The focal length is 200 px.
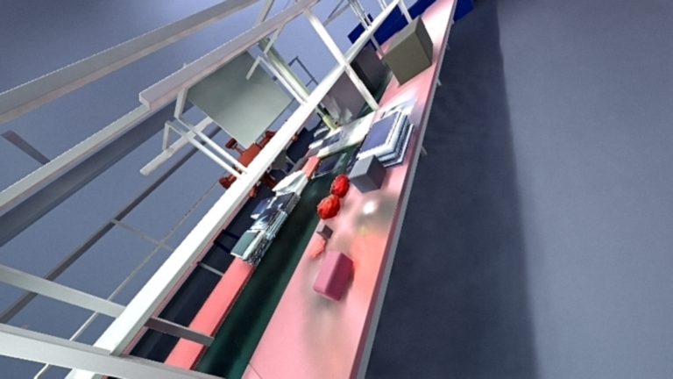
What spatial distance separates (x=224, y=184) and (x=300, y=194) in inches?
38.14

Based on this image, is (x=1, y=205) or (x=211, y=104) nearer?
(x=1, y=205)

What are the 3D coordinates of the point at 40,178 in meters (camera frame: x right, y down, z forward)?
(-1.237, -0.046, 0.853)

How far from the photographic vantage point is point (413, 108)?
132.0cm

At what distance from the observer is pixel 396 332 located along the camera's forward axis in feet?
4.006

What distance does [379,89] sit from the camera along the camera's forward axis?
85.52 inches

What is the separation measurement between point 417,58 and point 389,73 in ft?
2.703

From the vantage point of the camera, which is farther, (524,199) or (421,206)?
(421,206)

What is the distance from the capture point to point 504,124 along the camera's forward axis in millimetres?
1692

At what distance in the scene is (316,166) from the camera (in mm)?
1870

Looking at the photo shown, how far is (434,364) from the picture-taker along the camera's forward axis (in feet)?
3.332

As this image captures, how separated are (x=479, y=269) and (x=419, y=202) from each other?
2.329 feet

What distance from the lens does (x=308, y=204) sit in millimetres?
1467

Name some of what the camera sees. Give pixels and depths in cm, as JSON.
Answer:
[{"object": "dark olive-grey box", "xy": [405, 58], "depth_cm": 159.1}, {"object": "teal-grey rectangular slab", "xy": [244, 243], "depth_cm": 141.2}, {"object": "pink block", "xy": [330, 285], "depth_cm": 69.7}, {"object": "blue-grey box", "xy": [366, 178], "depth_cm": 96.1}]

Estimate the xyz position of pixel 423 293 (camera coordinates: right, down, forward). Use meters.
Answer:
(0.540, 0.643, 1.262)

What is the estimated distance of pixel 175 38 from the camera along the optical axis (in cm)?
83.4

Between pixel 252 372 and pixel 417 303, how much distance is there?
94.3 centimetres

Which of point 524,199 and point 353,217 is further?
point 524,199
